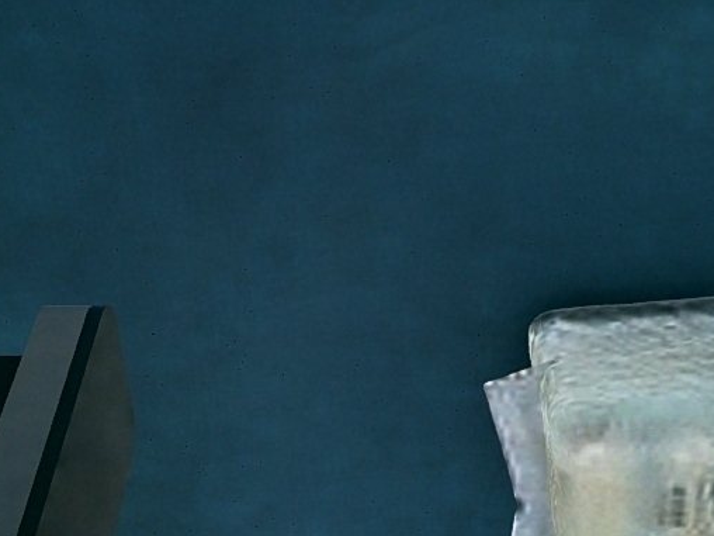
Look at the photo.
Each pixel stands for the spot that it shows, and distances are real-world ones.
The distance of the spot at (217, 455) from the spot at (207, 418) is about 0.02 m.
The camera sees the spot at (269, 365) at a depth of 0.48 m.
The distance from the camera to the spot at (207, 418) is 0.49 m.
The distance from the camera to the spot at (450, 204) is 0.43 m.
